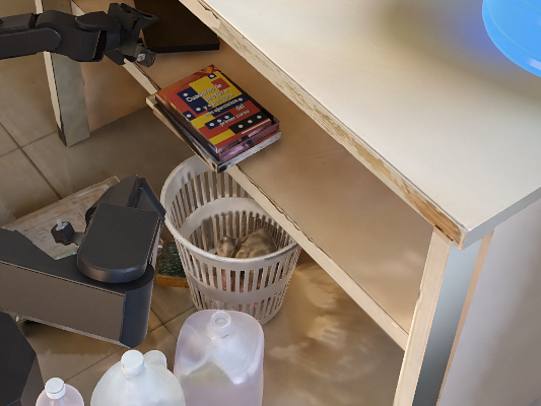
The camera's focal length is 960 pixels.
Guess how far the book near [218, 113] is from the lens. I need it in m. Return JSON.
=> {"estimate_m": 1.67}
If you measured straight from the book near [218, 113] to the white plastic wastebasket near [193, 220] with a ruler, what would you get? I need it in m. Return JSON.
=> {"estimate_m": 0.32}
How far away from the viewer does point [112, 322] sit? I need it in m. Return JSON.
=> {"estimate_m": 1.10}
